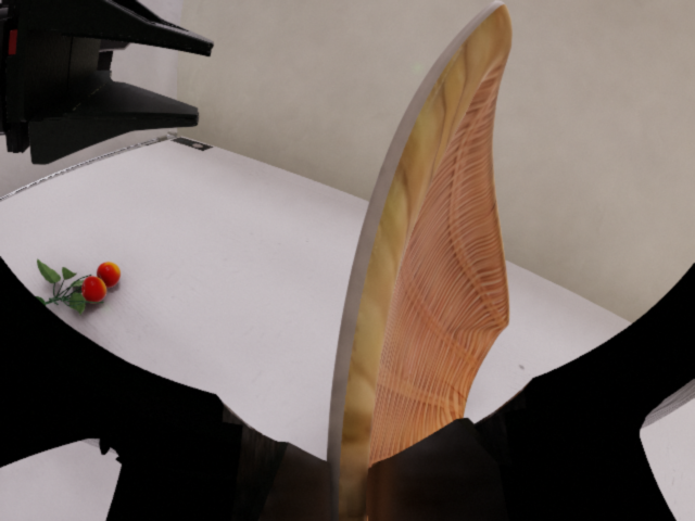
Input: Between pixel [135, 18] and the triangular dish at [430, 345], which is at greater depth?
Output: the triangular dish at [430, 345]
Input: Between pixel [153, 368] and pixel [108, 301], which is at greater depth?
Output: pixel [108, 301]
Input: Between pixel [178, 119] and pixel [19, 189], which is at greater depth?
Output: pixel [19, 189]
